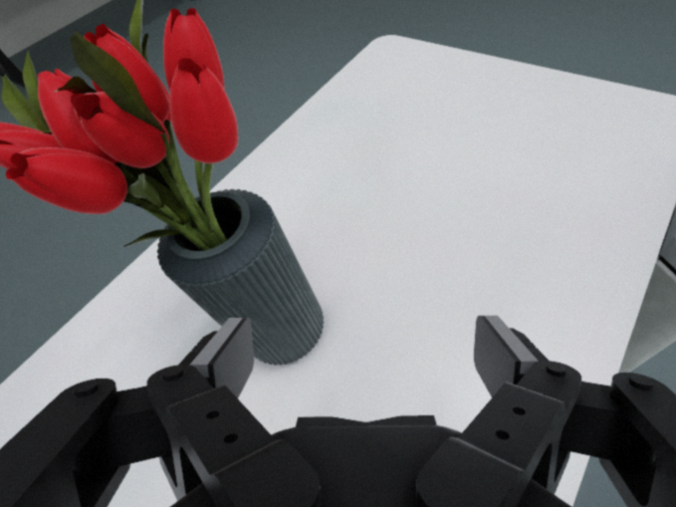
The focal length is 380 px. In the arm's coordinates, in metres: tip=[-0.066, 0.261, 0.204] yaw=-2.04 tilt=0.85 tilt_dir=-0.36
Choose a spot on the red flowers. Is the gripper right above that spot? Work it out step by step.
Red flowers: pixel (107, 141)
Going straight down, the gripper lands at: (399, 439)
Error right in the image ≈ -0.124 m
Error up in the image ≈ 0.095 m
Image right, in the arm's axes = (cos(yaw), sin(yaw)) = (cos(-2.04), sin(-2.04)) = (-0.452, -0.892)
Image up, in the arm's axes = (-sin(yaw), cos(yaw)) = (0.892, -0.452)
Move = error right × image right + error up × image up = -0.124 × (-0.452, -0.892) + 0.095 × (0.892, -0.452) = (0.141, 0.068) m
Target = tip + move = (-0.066, 0.261) + (0.141, 0.068) = (0.075, 0.329) m
Length of the move = √(0.141² + 0.068²) = 0.157 m
Lined up (within 0.02 m)? 0.157 ≥ 0.02, so no
